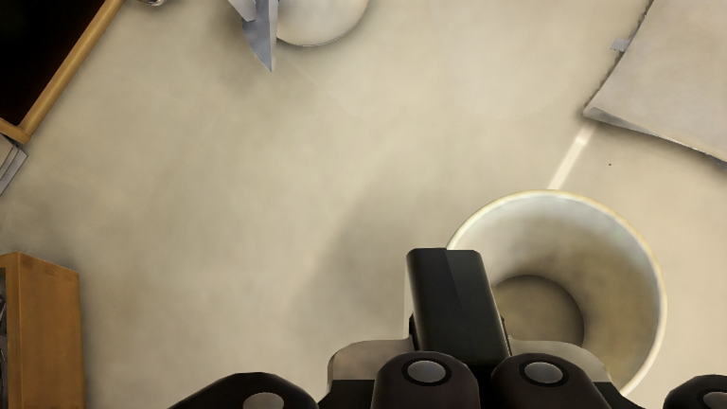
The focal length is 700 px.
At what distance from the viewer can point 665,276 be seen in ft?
1.241

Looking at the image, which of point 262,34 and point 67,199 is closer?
point 262,34

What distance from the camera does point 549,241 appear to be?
0.331 metres

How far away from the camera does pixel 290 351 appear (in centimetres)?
40.1

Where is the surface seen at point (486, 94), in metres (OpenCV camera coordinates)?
(0.074, -0.067, 0.425)

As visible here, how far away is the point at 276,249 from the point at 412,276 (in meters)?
0.313

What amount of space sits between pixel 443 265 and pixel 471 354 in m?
0.026

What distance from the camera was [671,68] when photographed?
39.8 centimetres

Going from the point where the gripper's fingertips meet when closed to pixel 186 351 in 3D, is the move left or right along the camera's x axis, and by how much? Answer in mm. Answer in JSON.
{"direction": "left", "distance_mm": 118}

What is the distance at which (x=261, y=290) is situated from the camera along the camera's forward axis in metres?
0.414

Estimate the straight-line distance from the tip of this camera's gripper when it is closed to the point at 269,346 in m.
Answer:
0.292

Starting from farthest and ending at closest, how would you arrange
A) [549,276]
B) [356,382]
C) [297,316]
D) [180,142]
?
[180,142] → [297,316] → [549,276] → [356,382]

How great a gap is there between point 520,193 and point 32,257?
271 mm

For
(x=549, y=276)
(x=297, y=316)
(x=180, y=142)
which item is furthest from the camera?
(x=180, y=142)

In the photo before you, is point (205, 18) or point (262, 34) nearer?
point (262, 34)

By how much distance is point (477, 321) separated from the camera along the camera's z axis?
0.323 feet

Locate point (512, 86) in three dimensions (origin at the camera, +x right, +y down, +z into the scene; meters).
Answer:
(0.090, -0.071, 0.423)

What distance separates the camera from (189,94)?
0.459 m

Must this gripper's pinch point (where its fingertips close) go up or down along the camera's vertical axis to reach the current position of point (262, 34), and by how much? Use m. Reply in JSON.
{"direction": "up", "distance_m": 0.113}

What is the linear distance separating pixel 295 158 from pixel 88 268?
146 millimetres

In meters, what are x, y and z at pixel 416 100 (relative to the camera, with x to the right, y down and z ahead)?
(0.033, -0.063, 0.431)

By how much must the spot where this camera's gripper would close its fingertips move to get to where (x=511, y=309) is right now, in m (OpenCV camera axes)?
(0.065, 0.039, 0.253)

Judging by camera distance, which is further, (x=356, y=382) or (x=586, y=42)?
(x=586, y=42)

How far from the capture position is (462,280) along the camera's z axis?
11.0 cm

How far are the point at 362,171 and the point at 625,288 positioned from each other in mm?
176

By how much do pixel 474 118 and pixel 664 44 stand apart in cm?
11.5

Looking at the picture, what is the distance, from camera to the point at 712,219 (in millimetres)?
382
